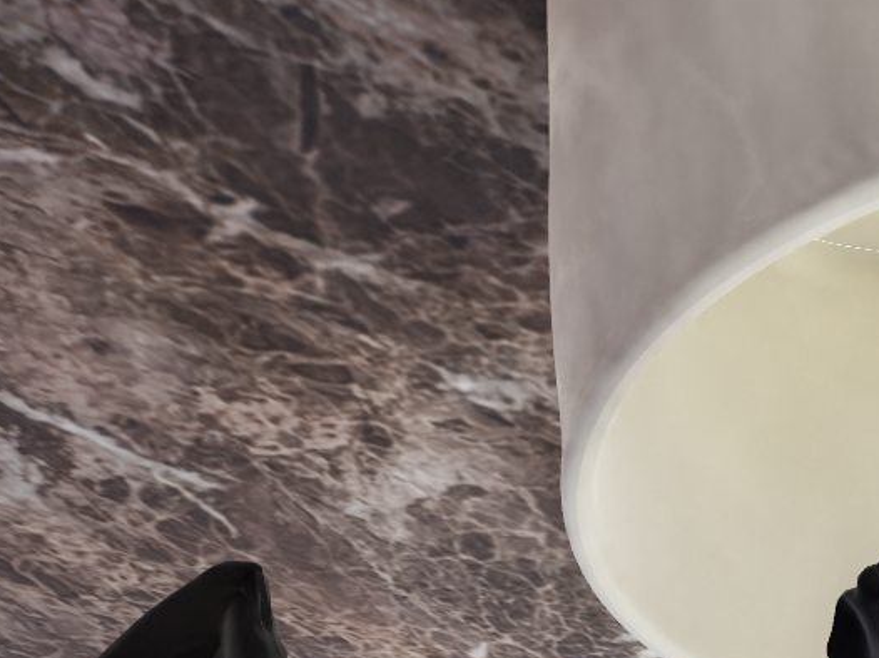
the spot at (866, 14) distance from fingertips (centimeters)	4.7
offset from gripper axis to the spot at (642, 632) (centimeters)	right 1.1 / down 2.9
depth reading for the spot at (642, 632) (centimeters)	13.1
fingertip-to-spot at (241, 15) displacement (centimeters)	left 3.7 / up 0.9 / forward 11.7
